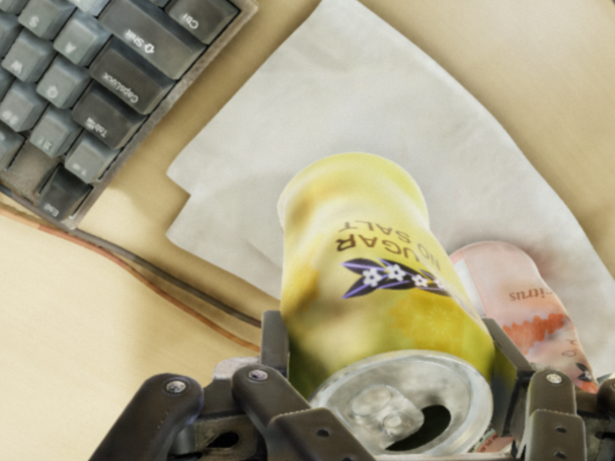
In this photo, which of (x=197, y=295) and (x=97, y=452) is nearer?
(x=97, y=452)

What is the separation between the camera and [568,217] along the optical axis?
0.249 meters

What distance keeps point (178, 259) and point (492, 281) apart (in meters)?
0.162

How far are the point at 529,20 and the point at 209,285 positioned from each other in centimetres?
21.2

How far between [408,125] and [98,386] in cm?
25.8

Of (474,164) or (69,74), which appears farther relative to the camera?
(474,164)

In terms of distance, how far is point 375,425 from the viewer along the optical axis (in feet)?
0.445

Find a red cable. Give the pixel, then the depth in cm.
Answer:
(44, 227), 25.2 cm

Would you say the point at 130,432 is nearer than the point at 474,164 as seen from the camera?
Yes

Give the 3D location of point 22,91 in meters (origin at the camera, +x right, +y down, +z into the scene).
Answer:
(-0.114, -0.059, 0.188)

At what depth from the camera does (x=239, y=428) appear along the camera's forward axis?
112mm

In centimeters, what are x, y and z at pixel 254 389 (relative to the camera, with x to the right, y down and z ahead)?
(-1.1, 3.4, 11.0)

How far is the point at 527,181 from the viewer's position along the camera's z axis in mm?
245

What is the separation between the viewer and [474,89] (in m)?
0.232

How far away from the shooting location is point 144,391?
105 millimetres

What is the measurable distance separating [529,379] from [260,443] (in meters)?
0.072

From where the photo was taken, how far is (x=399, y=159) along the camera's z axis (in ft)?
0.809

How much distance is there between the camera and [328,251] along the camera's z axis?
5.71 inches
